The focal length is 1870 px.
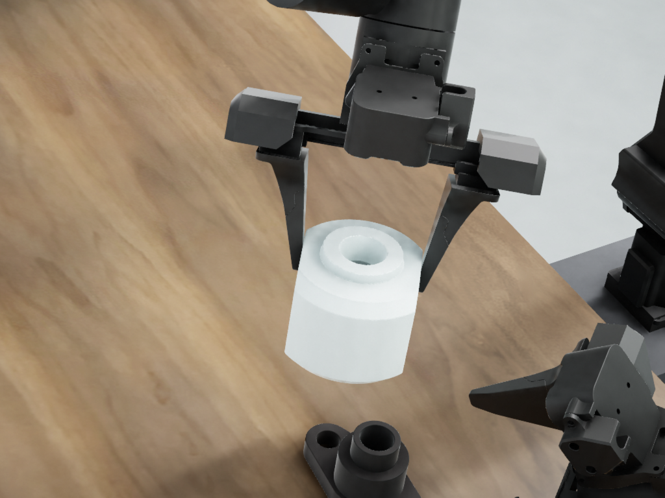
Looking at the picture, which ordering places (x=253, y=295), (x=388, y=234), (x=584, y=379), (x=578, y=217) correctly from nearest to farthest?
(x=584, y=379) → (x=388, y=234) → (x=253, y=295) → (x=578, y=217)

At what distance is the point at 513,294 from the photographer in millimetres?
1326

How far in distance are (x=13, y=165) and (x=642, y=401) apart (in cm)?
54.8

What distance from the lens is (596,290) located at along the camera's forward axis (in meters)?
1.49

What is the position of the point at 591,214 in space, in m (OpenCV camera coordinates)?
(0.363, -0.049, 2.622)

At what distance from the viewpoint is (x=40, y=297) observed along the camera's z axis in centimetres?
126.5

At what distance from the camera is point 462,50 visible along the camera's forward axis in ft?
9.49

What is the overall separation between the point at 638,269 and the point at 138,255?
0.40 metres

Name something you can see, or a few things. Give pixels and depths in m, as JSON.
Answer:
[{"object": "black holder", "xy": [370, 474], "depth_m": 1.130}]

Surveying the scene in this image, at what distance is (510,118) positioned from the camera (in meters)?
2.77

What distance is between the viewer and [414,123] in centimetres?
102.2

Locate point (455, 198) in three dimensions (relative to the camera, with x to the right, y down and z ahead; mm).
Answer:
(72, -29, 1088)

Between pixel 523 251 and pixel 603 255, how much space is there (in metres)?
0.18

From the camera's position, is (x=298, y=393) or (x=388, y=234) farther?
(x=298, y=393)

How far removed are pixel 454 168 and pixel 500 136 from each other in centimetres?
3.3

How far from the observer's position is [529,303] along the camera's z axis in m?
1.32

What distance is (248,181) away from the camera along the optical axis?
1.39 m
